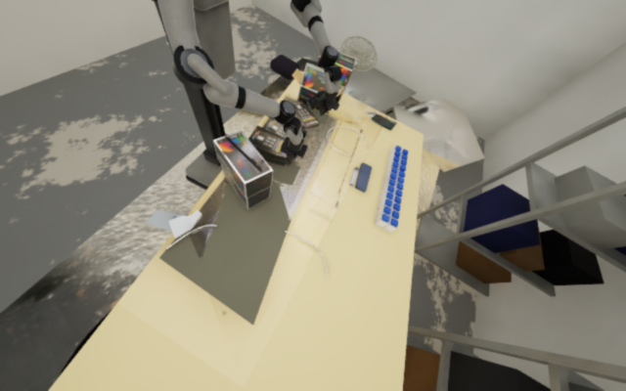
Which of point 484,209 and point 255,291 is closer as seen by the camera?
point 255,291

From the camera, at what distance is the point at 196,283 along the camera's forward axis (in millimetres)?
617

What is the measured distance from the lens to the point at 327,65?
789 mm

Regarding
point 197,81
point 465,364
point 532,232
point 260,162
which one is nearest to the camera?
point 197,81

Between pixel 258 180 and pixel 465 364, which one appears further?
pixel 465 364

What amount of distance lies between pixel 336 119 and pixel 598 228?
1280 millimetres

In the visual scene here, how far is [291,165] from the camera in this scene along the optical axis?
90.7 cm

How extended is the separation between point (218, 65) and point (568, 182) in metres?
1.796

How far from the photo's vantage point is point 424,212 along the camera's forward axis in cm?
182.2

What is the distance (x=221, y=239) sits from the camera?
0.692 meters

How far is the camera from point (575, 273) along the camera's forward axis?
3.766 ft

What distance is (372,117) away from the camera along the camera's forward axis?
119.7 centimetres

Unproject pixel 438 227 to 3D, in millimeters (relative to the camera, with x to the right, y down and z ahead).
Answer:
(1166, 295, 1819)

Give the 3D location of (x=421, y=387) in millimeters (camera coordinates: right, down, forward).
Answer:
(587, 1044, 1065)

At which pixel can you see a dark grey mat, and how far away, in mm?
(218, 262), 659 mm

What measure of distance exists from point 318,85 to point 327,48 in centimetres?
25.0

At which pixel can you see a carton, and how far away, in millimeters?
[246, 175], 600 millimeters

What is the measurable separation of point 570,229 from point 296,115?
4.645 ft

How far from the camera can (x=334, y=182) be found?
0.922m
